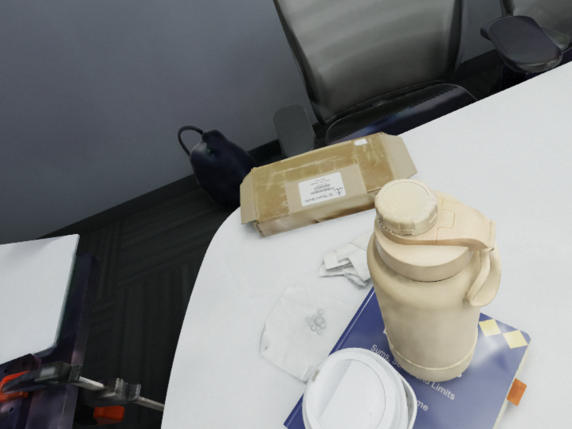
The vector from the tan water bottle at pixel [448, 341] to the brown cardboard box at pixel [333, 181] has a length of 358 millimetres.
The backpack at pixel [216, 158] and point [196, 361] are 1054 millimetres apart.
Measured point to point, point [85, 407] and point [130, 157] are 1450 millimetres apart.
